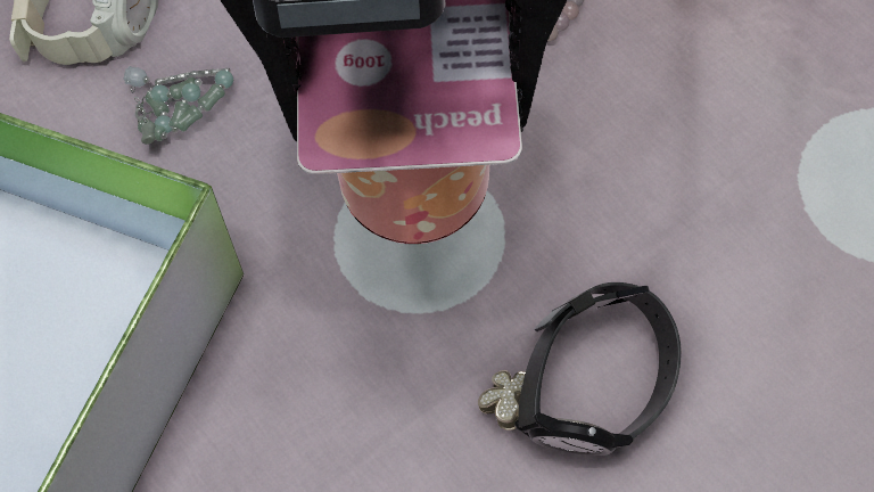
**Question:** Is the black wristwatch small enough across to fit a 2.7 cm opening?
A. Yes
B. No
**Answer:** B

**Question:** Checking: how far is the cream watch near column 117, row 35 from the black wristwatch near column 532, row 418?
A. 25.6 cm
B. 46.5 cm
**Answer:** A

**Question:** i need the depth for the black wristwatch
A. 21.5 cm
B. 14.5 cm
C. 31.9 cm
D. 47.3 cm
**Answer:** D

